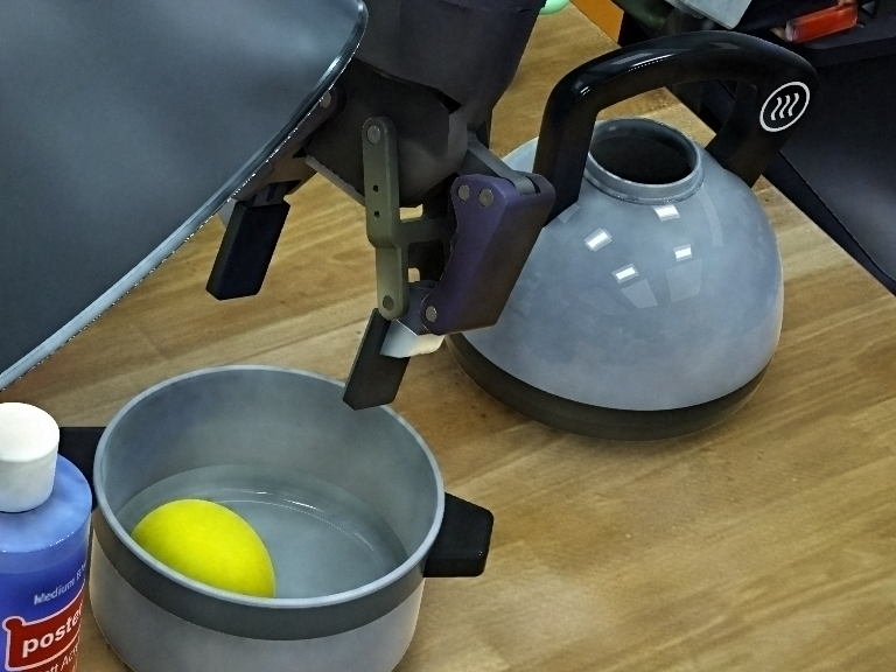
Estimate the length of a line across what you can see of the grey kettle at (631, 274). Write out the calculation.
Real span ≈ 16.4 cm
Endpoints: (580, 434), (711, 30)
Span in pixels = √((711 - 580)² + (434 - 30)²) = 425 px
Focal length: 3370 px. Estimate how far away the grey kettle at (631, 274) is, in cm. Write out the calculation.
Depth = focal length · real span / span in pixels = 3370 · 16.4 / 425 = 130.0 cm
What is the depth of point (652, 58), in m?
1.275
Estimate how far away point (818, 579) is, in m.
1.277
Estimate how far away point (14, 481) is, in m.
1.028
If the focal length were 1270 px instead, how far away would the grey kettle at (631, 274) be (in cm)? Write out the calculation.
Depth = focal length · real span / span in pixels = 1270 · 16.4 / 425 = 49.0 cm
